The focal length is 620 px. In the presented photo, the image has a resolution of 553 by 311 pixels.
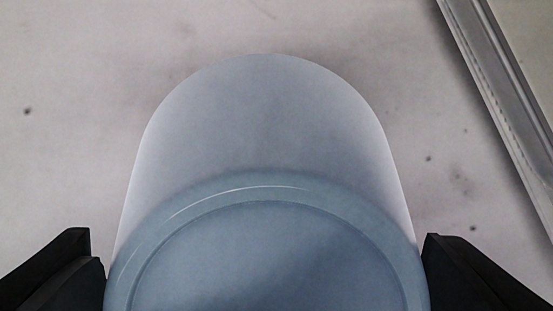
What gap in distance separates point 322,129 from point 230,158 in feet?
0.08

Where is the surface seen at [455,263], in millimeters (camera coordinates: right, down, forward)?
(30, 18, 106)

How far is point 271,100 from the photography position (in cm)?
13.1

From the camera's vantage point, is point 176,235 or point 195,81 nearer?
point 176,235

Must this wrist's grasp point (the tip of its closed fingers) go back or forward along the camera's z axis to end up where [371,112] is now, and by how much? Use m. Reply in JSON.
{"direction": "forward", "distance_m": 0.044}

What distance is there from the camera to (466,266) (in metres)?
0.10

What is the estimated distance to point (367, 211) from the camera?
0.10 m

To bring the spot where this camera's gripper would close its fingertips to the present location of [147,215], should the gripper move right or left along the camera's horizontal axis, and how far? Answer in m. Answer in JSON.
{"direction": "left", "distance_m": 0.019}

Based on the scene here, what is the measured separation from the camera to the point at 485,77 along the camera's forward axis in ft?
0.66

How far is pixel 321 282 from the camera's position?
0.10 metres

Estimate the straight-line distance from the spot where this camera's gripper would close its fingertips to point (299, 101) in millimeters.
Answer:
37

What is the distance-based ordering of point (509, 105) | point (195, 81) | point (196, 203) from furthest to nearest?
1. point (509, 105)
2. point (195, 81)
3. point (196, 203)

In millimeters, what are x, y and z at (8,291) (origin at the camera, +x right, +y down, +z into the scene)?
(-40, 20, 93)

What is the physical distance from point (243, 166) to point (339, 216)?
1.7 cm

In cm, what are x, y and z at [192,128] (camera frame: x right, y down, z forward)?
(-1.7, -0.5, 12.5)

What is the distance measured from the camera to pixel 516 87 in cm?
18.8

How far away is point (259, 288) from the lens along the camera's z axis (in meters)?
0.10

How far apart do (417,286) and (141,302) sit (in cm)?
4.5

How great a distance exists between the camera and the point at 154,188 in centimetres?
10.9

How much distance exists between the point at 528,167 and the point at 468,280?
119 millimetres

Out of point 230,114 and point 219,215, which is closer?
point 219,215

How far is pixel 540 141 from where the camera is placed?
190 millimetres

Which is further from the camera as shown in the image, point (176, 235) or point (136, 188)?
point (136, 188)

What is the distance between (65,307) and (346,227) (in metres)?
0.05

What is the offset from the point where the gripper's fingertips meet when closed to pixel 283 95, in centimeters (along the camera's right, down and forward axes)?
(0.4, -3.7, 0.8)

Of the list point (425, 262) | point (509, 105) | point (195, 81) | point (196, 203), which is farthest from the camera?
point (509, 105)
